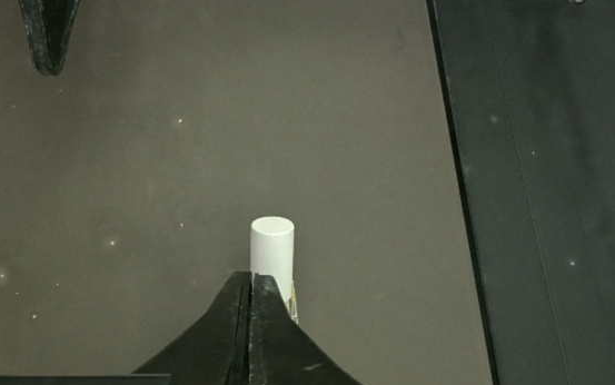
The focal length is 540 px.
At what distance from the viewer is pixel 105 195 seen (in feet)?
0.810

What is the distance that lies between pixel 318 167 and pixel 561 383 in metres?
0.137

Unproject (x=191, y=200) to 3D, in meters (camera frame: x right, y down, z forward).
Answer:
(-0.054, 0.004, 0.249)

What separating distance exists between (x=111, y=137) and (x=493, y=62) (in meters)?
0.199

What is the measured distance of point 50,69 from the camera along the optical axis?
17.7 centimetres

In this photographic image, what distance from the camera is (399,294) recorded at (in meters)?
0.239

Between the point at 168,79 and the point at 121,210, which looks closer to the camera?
the point at 121,210

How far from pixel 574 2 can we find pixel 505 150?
0.103m

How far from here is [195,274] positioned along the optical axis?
0.235 m

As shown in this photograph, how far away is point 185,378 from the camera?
0.243 ft

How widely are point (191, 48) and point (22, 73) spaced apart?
0.088 m

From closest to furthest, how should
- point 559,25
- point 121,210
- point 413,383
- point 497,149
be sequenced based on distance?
point 413,383
point 121,210
point 497,149
point 559,25

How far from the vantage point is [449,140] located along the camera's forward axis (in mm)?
274

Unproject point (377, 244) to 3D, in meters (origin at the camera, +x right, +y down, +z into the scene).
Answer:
(0.031, 0.024, 0.248)

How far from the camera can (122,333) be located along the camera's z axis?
22.2 centimetres

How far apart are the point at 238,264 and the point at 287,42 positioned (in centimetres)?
12.5

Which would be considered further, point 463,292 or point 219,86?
point 219,86

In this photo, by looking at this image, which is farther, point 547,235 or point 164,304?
point 547,235

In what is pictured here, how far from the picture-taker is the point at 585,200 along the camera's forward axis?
0.262m

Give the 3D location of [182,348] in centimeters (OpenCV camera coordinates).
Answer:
(-2.0, 2.6, 8.7)

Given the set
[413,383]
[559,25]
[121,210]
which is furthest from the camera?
[559,25]

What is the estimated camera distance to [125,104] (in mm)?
268

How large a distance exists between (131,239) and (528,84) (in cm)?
21.2
